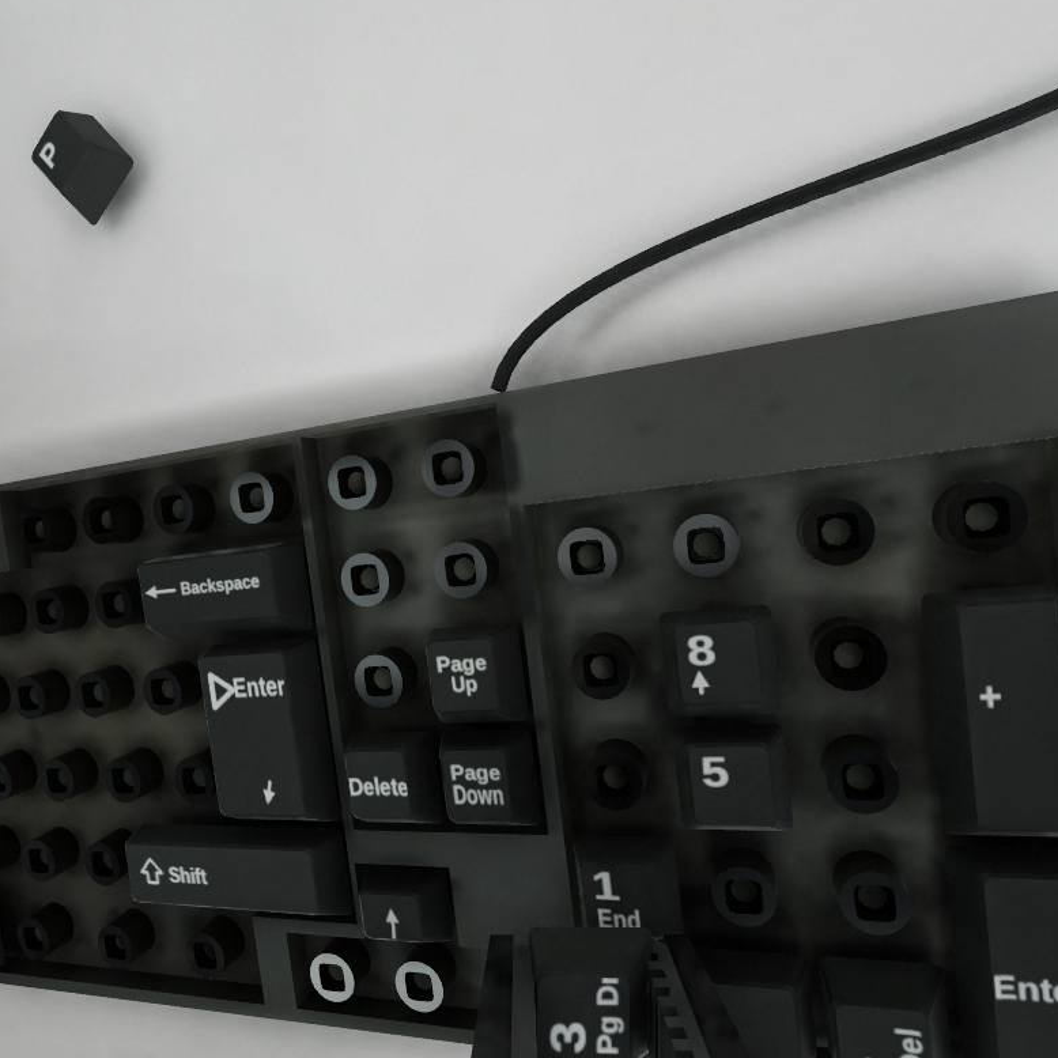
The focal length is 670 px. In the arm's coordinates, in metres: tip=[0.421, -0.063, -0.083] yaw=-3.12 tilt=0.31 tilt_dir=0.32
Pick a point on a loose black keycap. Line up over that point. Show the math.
Loose black keycap: at (76, 142)
Spot straight below the gripper: (607, 918)
Gap right in the image ≈ -0.121 m
Gap up in the image ≈ 0.153 m
Image right, in the arm's axes = (cos(yaw), sin(yaw)) = (cos(-3.12), sin(-3.12)) = (-1.000, -0.022)
Image up, in the arm's axes = (-sin(yaw), cos(yaw)) = (0.022, -1.000)
Move = gap right × image right + gap up × image up = -0.121 × (-1.000, -0.022) + 0.153 × (0.022, -1.000) = (0.124, -0.150) m
Target = tip + move = (0.421, -0.063) + (0.124, -0.150) = (0.545, -0.213) m
Length of the move = √(0.124² + (-0.150)²) = 0.195 m
Lined up before the move (within 0.02 m)? 0.195 ≥ 0.02, so no
